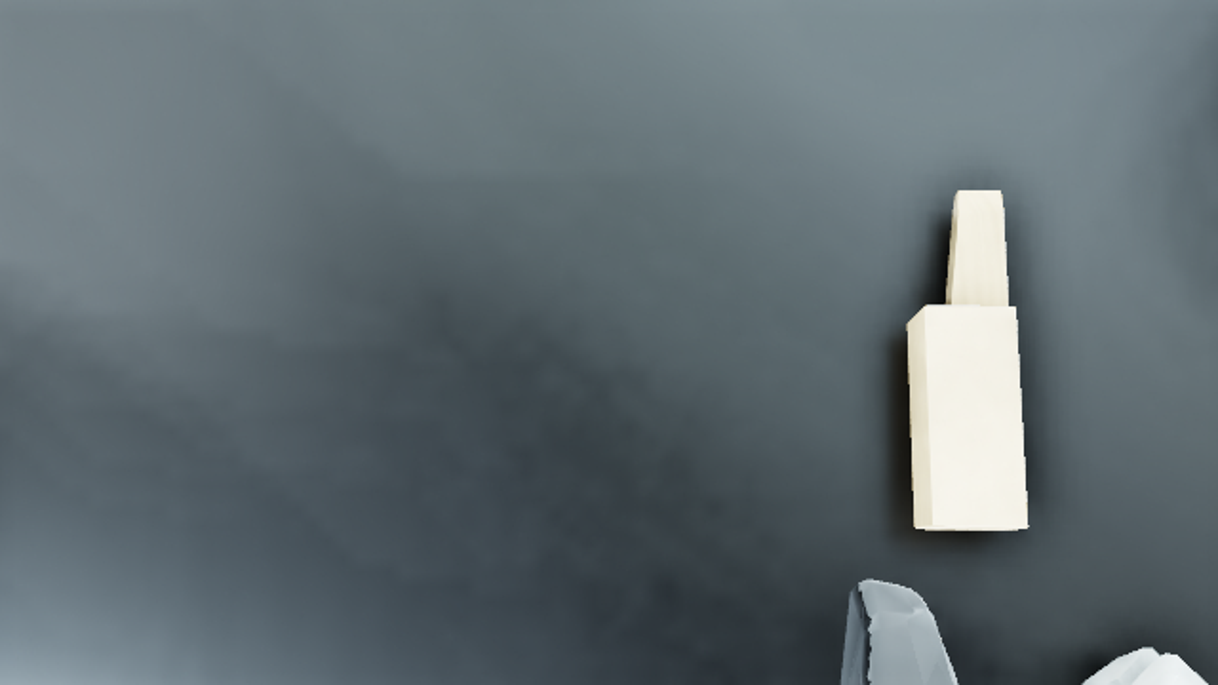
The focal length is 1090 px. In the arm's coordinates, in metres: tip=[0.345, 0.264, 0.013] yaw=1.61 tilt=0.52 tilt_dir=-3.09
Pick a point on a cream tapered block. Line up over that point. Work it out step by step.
Cream tapered block: at (965, 438)
Going straight down, the gripper lands at: (960, 632)
Gap right in the image ≈ -0.001 m
Gap up in the image ≈ 0.028 m
Image right, in the arm's axes = (cos(yaw), sin(yaw)) = (cos(1.61), sin(1.61)) = (-0.039, 0.999)
Image up, in the arm's axes = (-sin(yaw), cos(yaw)) = (-0.999, -0.039)
Move = gap right * image right + gap up * image up = -0.001 * (-0.039, 0.999) + 0.028 * (-0.999, -0.039) = (-0.028, -0.002) m
New position = tip + move = (0.345, 0.264) + (-0.028, -0.002) = (0.317, 0.262) m
Length of the move = sqrt((-0.028)^2 + (-0.002)^2) = 0.028 m
Already lined up (within 0.02 m)? 0.028 >= 0.02, so no
